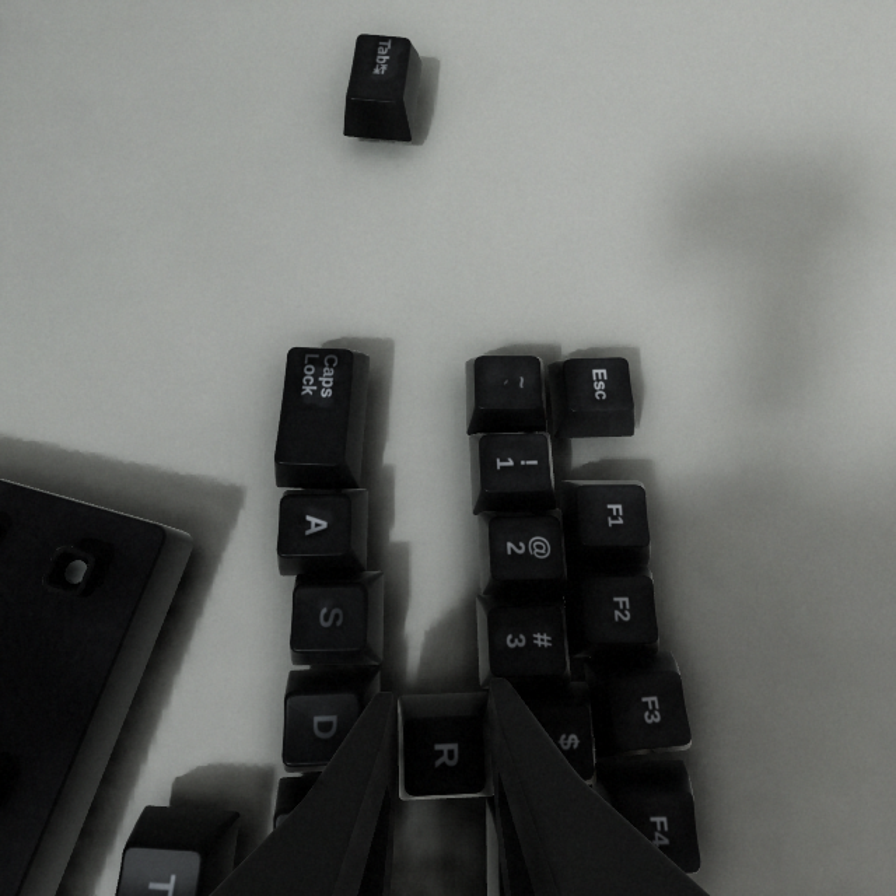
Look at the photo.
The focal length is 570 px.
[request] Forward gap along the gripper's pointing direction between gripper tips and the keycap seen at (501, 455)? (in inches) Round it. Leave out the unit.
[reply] 1
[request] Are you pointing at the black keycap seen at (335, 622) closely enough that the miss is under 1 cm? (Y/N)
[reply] N
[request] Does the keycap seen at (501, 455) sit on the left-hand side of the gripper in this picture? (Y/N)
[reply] N
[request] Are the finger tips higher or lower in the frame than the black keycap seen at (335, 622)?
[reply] lower
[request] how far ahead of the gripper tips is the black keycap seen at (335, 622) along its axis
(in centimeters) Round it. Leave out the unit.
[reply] 1
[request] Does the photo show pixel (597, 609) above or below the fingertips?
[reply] above
